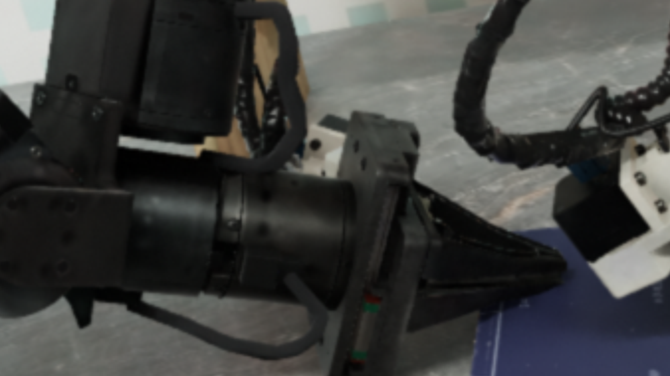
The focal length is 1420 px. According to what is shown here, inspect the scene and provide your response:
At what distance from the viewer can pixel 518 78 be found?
883 millimetres

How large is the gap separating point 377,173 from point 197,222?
0.073 meters

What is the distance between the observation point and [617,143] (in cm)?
52.0

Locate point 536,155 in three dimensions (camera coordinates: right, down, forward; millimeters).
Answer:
(70, -11, 491)

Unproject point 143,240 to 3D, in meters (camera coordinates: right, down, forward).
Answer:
(-0.074, 0.021, 0.561)

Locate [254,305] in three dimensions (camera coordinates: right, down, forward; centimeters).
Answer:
(-4.0, 5.9, 71.3)

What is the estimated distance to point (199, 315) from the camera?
0.717 meters

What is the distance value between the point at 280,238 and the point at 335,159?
6.6 centimetres

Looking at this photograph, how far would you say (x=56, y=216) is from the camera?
513mm

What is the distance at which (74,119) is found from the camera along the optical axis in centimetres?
55.2

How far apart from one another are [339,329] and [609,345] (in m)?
0.111

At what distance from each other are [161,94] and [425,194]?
138mm

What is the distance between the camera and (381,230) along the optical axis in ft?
1.888

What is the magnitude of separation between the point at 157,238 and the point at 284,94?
0.248ft

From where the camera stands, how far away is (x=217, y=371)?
26.29 inches

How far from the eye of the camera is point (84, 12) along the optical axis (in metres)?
0.550

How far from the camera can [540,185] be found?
0.753m
